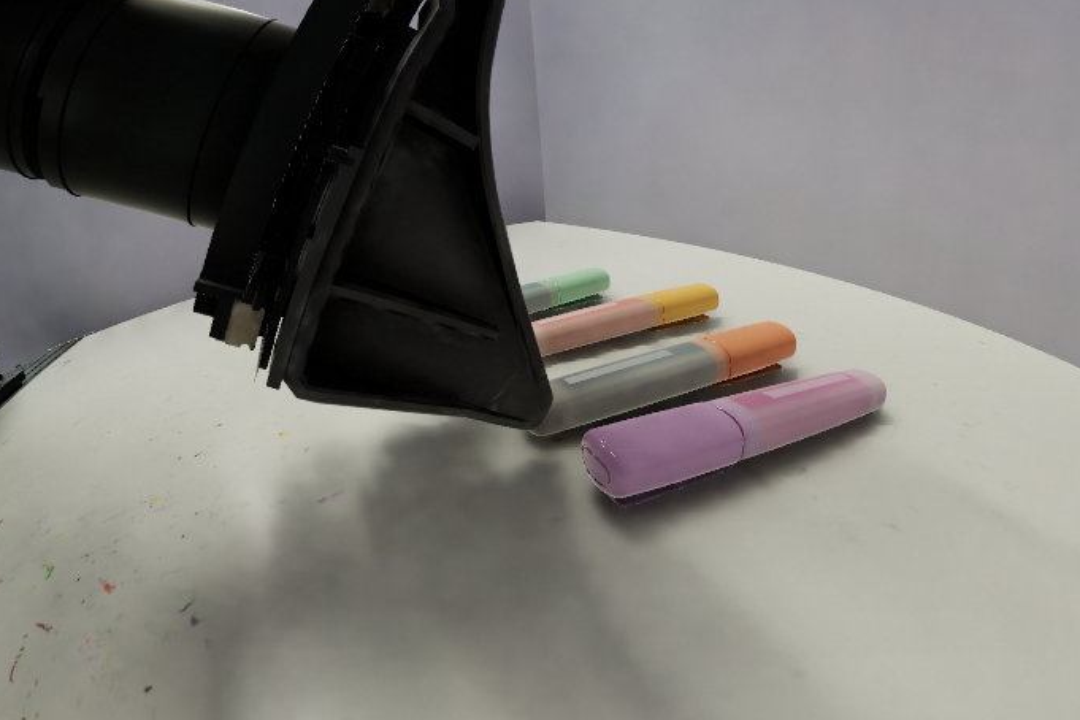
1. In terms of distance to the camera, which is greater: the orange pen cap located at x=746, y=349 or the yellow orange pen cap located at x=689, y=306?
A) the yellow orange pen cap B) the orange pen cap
A)
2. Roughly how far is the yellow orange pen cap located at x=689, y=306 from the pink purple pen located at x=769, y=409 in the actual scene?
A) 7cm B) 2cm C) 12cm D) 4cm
C)
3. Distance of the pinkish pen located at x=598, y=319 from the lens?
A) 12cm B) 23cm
B)
